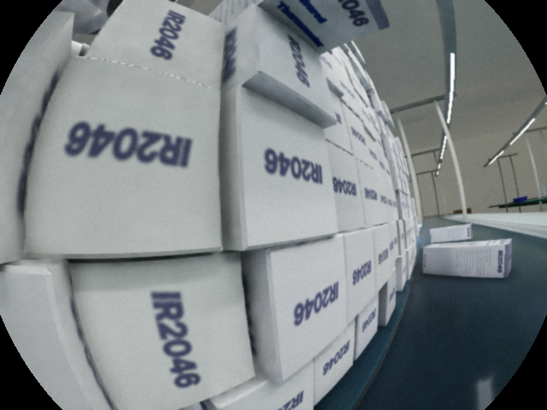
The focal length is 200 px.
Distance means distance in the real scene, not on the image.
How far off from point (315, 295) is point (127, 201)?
64 mm

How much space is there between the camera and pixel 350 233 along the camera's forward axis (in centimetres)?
9.6

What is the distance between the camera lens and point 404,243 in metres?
0.270

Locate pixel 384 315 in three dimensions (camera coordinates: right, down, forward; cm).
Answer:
(9.9, 9.9, 14.5)

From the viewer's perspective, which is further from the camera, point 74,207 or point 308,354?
point 308,354

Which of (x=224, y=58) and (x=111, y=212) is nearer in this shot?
(x=111, y=212)

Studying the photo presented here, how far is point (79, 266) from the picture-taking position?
27 mm

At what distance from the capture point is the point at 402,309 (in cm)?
17.0

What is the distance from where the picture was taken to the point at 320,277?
0.069 meters

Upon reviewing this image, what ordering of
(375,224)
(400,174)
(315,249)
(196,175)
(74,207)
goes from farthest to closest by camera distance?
1. (400,174)
2. (375,224)
3. (315,249)
4. (196,175)
5. (74,207)

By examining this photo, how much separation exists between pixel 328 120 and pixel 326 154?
15 mm

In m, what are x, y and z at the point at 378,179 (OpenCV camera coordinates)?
(0.099, -0.024, 0.173)

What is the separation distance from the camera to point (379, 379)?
0.280 ft

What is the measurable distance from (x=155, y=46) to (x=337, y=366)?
164 millimetres

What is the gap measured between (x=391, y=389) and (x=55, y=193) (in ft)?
0.554

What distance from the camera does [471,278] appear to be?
0.602ft

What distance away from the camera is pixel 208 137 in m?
0.049
